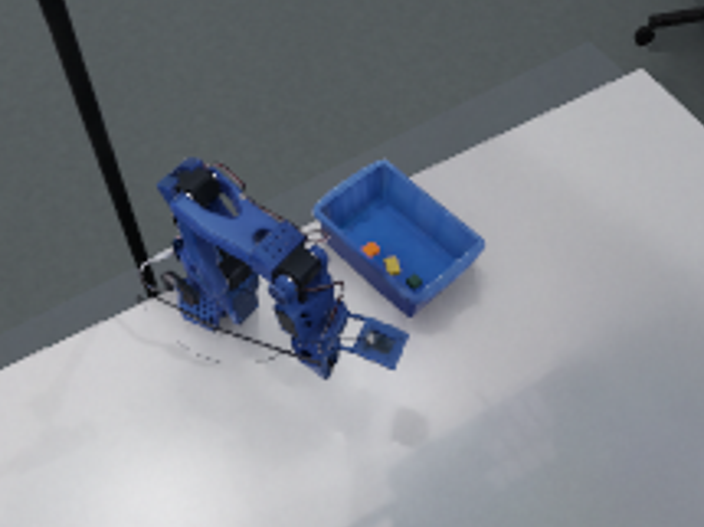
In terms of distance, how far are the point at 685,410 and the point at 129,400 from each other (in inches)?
27.34

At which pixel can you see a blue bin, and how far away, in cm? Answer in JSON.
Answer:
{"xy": [414, 214], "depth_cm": 94.2}

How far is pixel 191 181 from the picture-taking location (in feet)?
2.167

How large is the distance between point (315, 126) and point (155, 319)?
134.3 cm

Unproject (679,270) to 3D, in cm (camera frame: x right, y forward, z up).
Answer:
(44.0, 92.9, -2.1)

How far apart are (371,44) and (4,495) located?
1.926 metres

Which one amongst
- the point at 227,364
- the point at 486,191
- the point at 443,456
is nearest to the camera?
the point at 443,456

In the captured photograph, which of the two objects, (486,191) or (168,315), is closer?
(168,315)

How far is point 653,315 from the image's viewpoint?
0.885 metres

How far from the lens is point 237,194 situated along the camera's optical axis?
656 millimetres

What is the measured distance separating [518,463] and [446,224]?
32.7cm

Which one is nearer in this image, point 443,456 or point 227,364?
point 443,456

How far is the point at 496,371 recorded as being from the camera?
0.828 meters

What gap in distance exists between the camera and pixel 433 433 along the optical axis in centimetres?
77.5

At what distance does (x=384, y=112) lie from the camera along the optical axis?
2142 mm

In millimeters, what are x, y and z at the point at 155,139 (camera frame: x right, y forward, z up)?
(-606, 2050, 352)

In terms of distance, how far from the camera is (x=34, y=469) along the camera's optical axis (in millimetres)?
724

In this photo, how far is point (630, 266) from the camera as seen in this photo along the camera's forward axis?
0.929 metres
